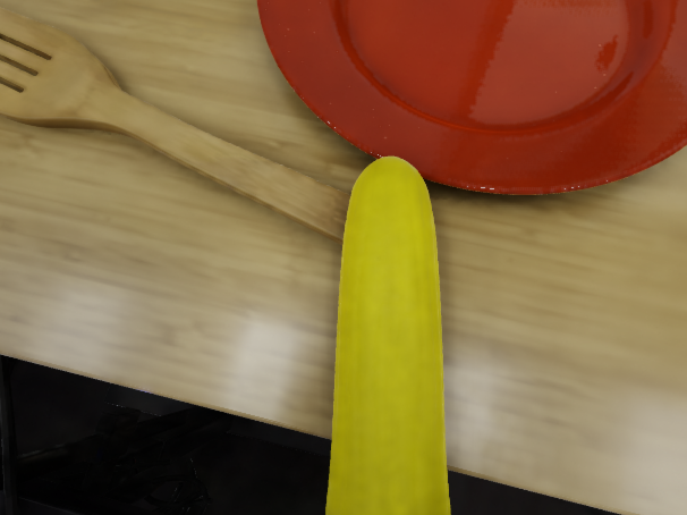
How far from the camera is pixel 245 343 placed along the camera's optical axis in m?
0.16

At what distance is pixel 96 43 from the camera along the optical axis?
8.40 inches

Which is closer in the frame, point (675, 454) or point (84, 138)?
point (675, 454)

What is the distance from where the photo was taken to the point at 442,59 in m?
0.18

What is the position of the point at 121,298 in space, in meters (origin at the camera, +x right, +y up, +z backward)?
(-0.105, -0.021, -0.167)

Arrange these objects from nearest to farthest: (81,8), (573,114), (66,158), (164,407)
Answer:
(573,114) → (66,158) → (81,8) → (164,407)

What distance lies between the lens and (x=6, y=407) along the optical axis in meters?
0.23

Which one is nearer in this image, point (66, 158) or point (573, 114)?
point (573, 114)

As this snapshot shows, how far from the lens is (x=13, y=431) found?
23.2 cm

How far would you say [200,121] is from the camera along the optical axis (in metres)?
0.19

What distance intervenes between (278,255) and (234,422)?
2.711 ft

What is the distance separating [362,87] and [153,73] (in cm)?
12.4

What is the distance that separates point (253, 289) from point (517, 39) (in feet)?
0.66

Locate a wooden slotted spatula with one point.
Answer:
[56, 86]

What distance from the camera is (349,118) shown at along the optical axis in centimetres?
15.8

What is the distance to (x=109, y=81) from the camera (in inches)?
7.56

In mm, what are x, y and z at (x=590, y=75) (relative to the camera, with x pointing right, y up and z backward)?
(136, 100, -174)

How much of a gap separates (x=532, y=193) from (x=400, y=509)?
5.13 inches
